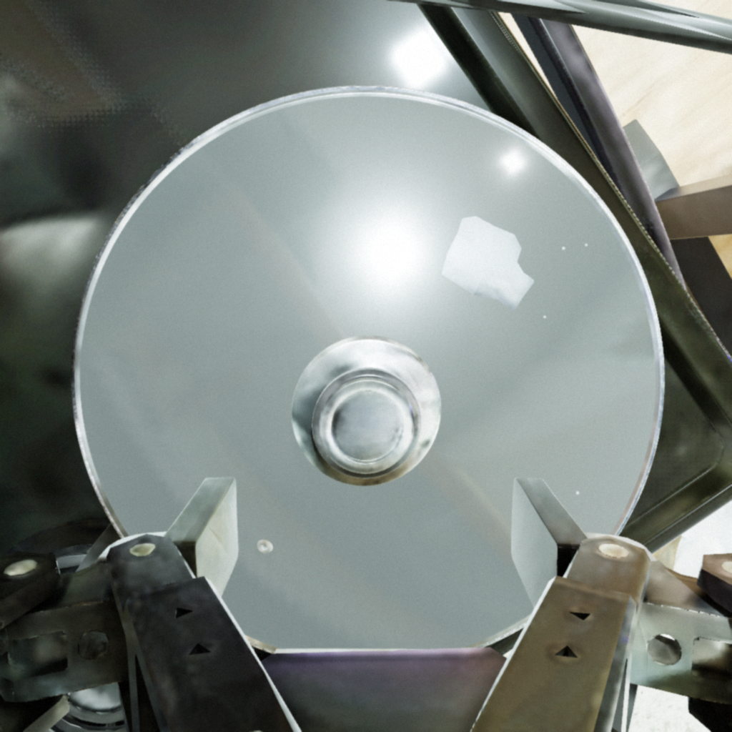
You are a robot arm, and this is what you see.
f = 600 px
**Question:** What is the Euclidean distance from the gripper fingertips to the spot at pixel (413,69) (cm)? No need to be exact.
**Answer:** 26

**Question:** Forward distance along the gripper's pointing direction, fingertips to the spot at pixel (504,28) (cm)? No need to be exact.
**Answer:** 18

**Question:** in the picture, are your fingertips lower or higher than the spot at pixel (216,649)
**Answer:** higher

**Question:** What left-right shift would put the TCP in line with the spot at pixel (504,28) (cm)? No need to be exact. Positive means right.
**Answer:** 7

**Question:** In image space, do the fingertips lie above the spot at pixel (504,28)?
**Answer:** nope

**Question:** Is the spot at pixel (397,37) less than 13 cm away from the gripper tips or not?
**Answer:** nope

